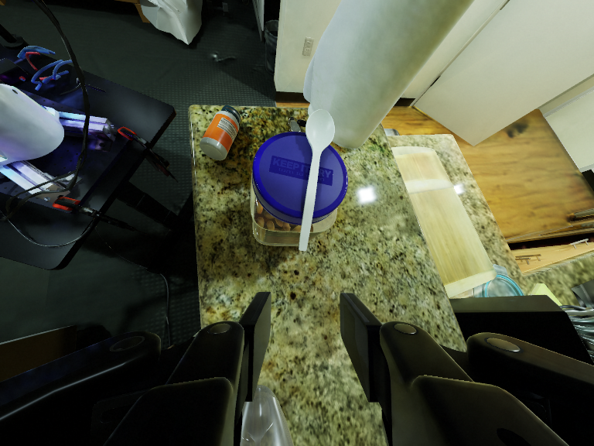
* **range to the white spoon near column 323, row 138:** 21.9 cm.
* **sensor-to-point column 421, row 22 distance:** 23.4 cm.
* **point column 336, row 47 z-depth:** 32.0 cm.
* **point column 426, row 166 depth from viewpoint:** 62.3 cm.
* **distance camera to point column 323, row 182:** 20.5 cm.
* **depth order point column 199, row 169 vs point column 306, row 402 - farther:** Point column 199, row 169.
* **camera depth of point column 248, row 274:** 32.2 cm.
